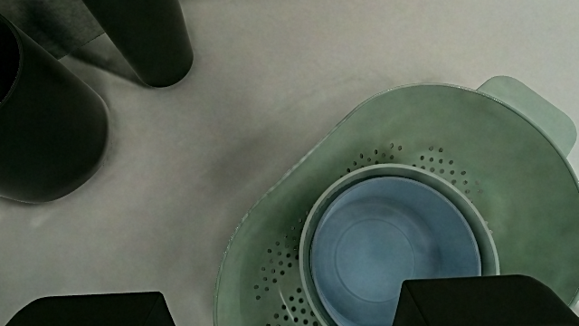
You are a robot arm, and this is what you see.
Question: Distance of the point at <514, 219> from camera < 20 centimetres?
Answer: no

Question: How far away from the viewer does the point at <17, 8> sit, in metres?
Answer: approximately 0.300 metres

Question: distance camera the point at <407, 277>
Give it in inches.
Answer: approximately 10.9 inches

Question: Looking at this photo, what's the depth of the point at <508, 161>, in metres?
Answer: approximately 0.281 metres

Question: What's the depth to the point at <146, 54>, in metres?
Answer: approximately 0.302 metres

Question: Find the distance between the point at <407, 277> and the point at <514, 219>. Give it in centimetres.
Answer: approximately 10.0 centimetres

